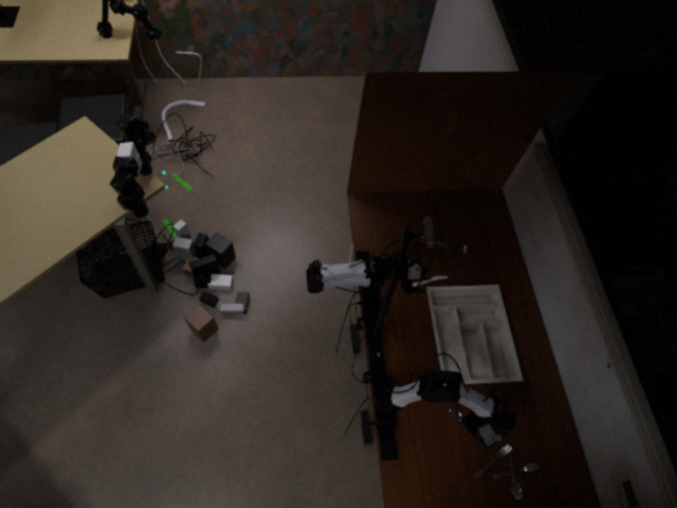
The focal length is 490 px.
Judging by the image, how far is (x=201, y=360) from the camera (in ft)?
8.972

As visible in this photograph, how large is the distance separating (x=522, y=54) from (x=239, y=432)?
2360mm

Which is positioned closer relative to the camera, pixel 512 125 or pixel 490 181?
pixel 512 125

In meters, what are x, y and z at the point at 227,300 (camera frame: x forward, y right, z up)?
(2.924, -0.656, -0.273)

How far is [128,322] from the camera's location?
2.814 m

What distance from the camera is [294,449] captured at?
254.0 cm

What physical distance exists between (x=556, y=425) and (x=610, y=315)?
50.6 centimetres

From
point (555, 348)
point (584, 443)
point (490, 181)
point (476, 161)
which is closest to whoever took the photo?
point (584, 443)

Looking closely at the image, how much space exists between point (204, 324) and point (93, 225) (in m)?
0.753

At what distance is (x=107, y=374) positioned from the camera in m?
2.662

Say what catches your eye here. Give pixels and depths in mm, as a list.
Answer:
- white container [478, 338]: 2110 mm

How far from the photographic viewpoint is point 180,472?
2450 millimetres

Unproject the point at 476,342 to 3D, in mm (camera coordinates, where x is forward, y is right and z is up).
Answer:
(2108, 591, -378)

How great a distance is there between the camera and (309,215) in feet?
10.708

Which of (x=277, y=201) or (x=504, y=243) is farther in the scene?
(x=277, y=201)

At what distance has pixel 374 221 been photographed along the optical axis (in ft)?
7.816

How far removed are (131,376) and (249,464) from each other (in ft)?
2.617

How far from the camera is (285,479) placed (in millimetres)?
2466
